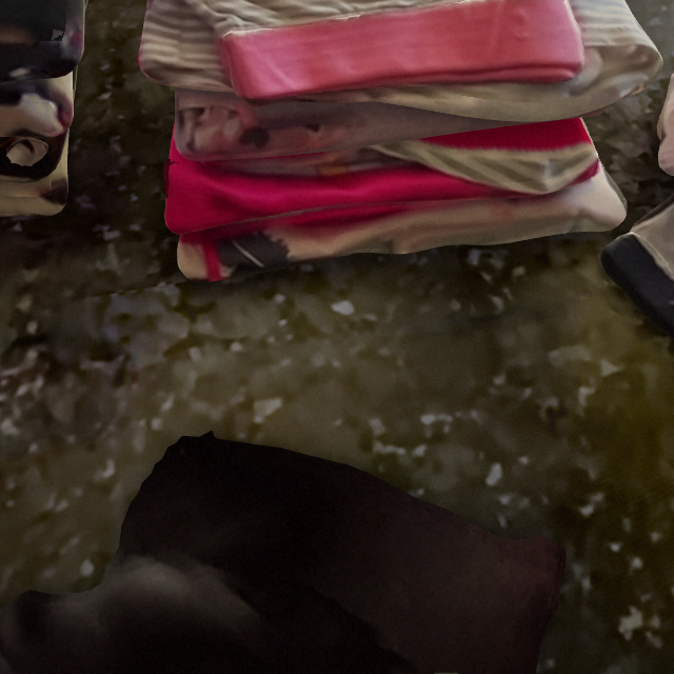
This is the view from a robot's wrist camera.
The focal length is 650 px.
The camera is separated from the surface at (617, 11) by thirty centimetres.
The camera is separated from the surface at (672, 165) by thirty-six centimetres.
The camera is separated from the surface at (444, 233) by thirty-three centimetres.
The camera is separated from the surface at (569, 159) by thirty-one centimetres.
